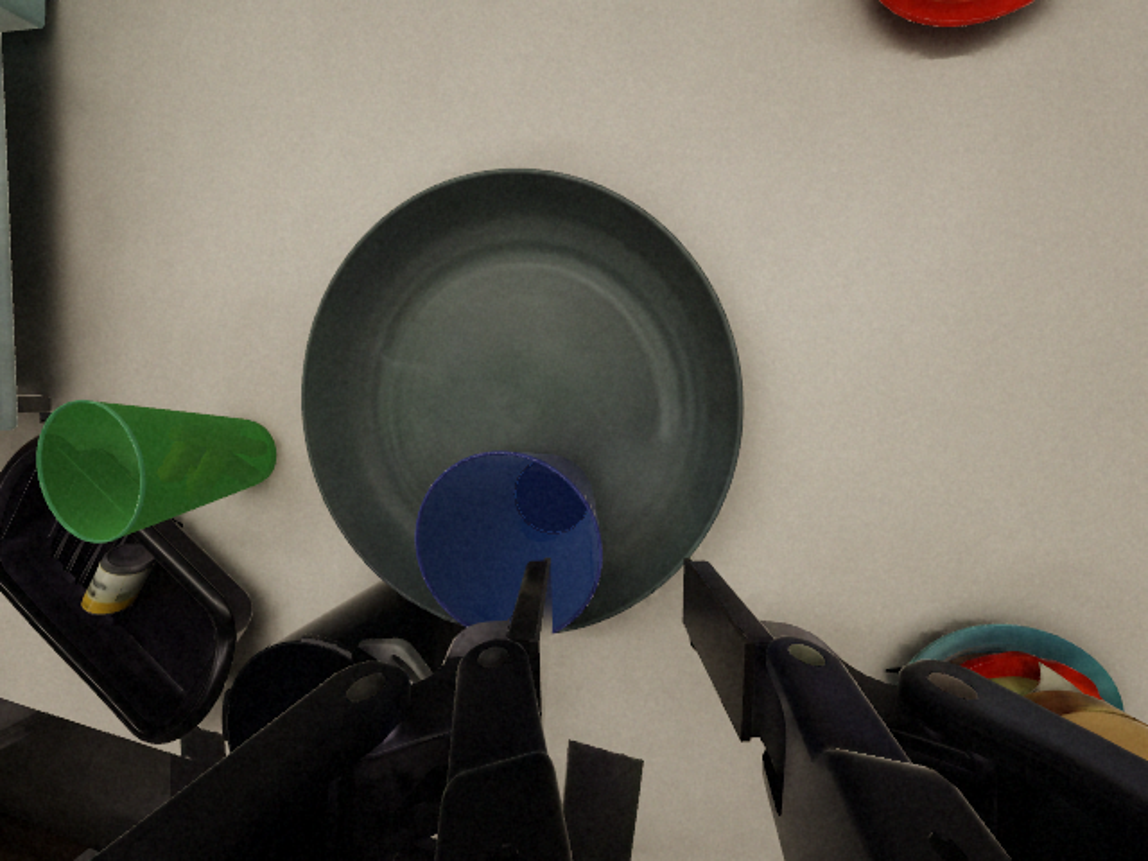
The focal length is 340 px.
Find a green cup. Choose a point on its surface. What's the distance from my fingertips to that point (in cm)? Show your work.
Where the fingertips would meet: pixel (617, 589), depth: about 10.6 cm
Green cup: pixel (130, 487), depth: about 22.2 cm
Ahead = object depth - fingertip depth = 22.2 - 10.6 = 11.6 cm
Right of the fingertips: about -30.0 cm
Down from the fingertips: about -1.2 cm
Straight-line distance = sqrt(ahead^2 + right^2 + down^2) = sqrt(11.6^2 + (-30.0)^2 + (-1.2)^2) = 32.2 cm
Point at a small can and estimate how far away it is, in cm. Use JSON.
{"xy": [119, 585], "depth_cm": 26.9}
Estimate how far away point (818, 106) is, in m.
0.180
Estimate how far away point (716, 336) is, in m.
0.169
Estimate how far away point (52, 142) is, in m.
0.277
